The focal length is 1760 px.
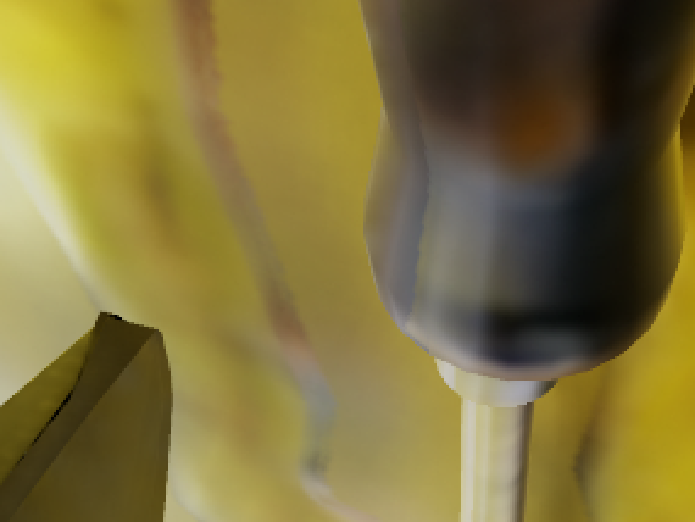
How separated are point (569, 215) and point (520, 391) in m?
0.034

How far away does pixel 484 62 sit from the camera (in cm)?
13.0

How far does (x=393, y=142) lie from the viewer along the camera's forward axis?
0.503 feet

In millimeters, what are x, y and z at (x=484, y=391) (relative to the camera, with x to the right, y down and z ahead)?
(14, 13, 178)

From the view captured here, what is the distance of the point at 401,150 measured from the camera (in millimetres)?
152

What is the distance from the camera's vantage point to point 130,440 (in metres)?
0.137

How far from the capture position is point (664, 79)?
135 mm

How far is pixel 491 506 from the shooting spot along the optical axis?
0.204 meters

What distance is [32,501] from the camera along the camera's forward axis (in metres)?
0.105

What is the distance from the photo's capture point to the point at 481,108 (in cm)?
13.5

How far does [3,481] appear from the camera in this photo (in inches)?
4.36

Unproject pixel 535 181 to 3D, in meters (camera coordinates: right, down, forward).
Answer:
(0.015, -0.006, 0.143)

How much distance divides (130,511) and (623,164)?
0.048 m

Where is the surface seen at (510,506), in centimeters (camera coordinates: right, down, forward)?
(1.9, 2.9, 20.5)
